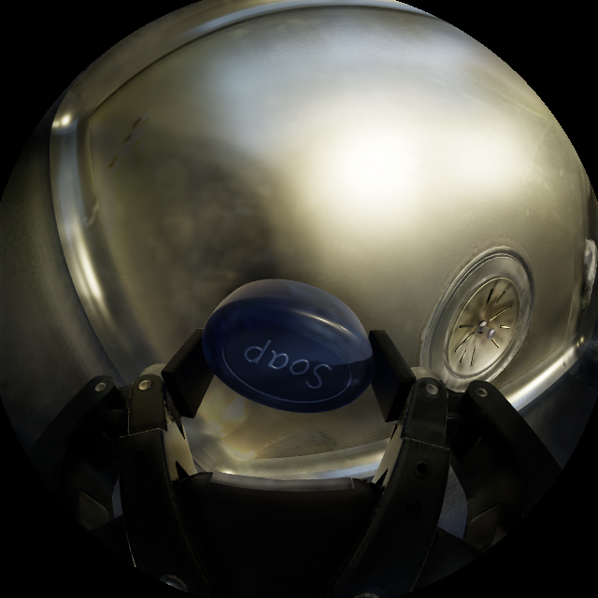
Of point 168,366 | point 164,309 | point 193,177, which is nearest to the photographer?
point 168,366

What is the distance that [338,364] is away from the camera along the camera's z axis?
8.1 centimetres

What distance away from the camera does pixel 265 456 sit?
0.523ft

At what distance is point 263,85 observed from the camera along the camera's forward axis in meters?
0.067

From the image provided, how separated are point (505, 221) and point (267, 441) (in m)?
0.238

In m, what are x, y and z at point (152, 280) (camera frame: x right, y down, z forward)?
(-0.084, -0.010, 0.104)

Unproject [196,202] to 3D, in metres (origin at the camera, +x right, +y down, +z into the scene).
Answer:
(-0.050, -0.047, 0.090)

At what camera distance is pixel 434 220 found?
9.1 centimetres

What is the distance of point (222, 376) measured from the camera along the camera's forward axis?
0.086 meters

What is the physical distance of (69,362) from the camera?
0.072 metres

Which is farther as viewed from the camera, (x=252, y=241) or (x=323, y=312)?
(x=252, y=241)

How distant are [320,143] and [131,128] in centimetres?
11.2

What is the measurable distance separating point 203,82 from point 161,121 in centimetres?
3.1

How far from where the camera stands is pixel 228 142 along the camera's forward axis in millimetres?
79

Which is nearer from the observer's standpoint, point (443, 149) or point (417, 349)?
point (443, 149)

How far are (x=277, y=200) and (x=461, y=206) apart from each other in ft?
0.320

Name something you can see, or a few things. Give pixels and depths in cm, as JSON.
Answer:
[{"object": "sink strainer", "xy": [479, 317], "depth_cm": 12.2}]

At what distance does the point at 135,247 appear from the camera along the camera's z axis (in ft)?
0.318
